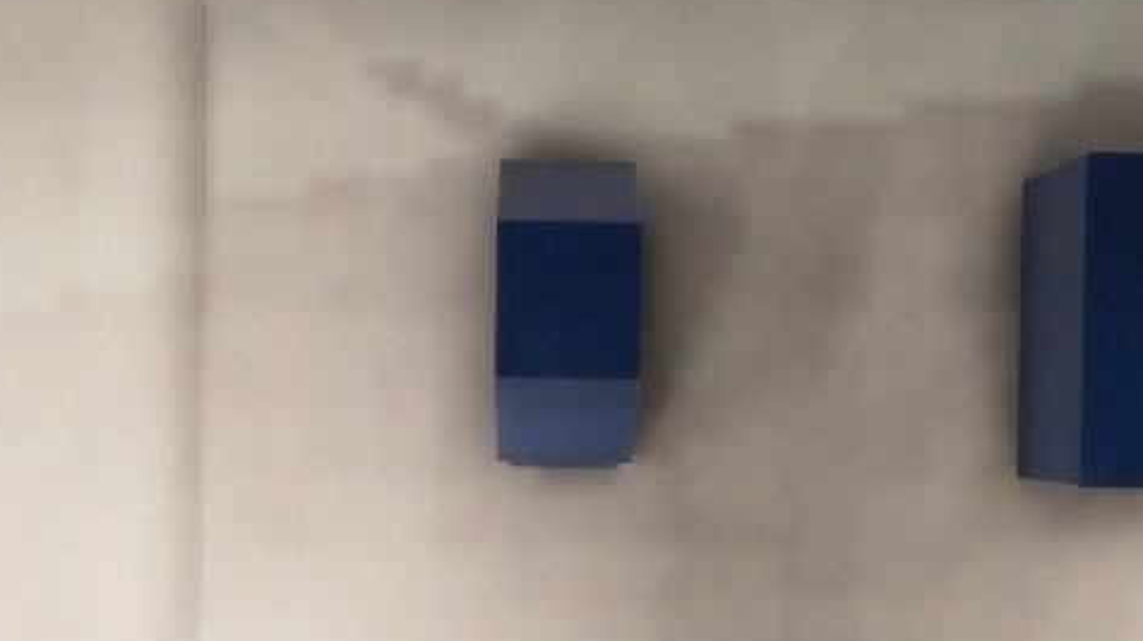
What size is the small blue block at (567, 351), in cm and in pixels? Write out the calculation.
True span ~ 2.0 cm
Edges: (567, 161), (567, 463)
Span in pixels = 463 - 161 = 302 px
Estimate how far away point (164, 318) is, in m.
0.128
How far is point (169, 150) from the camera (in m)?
0.127
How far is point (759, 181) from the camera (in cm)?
12.0
